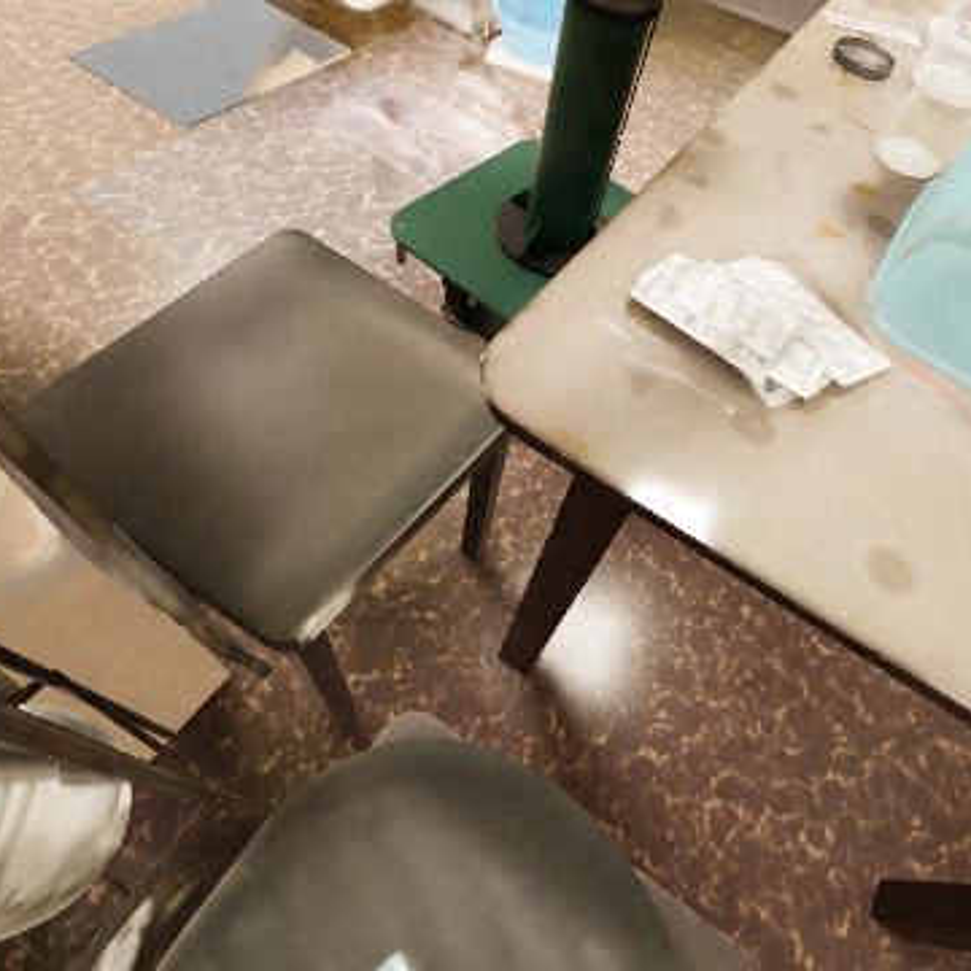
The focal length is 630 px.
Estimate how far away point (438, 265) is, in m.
1.165
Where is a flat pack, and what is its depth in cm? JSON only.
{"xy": [718, 300], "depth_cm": 45.6}
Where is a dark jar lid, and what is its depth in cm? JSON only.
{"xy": [880, 63], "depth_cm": 74.0}
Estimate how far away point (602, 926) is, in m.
0.506
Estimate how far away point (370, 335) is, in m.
0.744
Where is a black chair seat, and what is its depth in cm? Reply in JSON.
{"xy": [260, 451], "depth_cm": 64.4}
